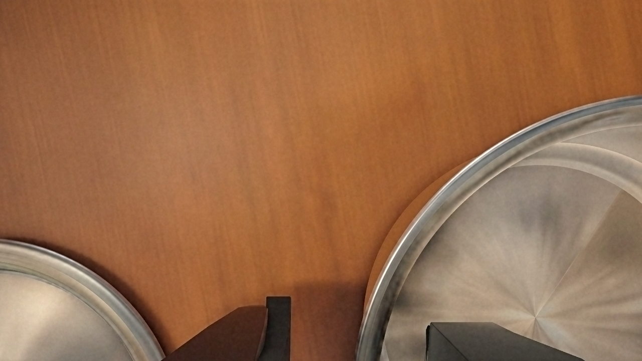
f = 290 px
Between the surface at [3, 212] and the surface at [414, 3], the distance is 4.7 in.
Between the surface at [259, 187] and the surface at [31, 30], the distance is 2.8 in.
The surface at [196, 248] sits 3.0 in from the camera.
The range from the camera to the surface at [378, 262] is 2.6 in.
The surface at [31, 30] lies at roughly 2.9 in from the camera.
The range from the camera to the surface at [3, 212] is 3.0 in.
